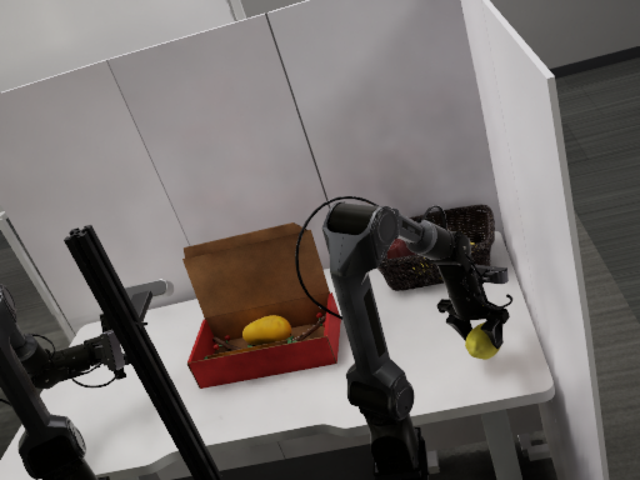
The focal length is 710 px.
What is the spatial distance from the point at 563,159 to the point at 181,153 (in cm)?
114.5

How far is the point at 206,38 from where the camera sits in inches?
62.11

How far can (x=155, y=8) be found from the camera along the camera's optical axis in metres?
2.218

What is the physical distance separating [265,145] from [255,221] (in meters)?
0.215

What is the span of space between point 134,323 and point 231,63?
81.3 centimetres

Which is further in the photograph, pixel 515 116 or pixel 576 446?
pixel 576 446

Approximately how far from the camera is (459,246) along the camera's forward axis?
1.204 m

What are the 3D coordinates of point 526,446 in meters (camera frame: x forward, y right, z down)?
(2.067, 0.605, 0.605)

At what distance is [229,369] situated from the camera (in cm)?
152.7

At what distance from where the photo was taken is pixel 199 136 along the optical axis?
1705 millimetres

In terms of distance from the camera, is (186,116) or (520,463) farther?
(520,463)

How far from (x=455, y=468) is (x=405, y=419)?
1.094 m

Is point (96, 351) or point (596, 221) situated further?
point (596, 221)

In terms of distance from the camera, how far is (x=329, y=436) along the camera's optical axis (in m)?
2.173

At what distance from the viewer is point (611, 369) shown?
226.8 cm

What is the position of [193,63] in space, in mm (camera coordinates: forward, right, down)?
(1611, -289, -404)

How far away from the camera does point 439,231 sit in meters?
1.167

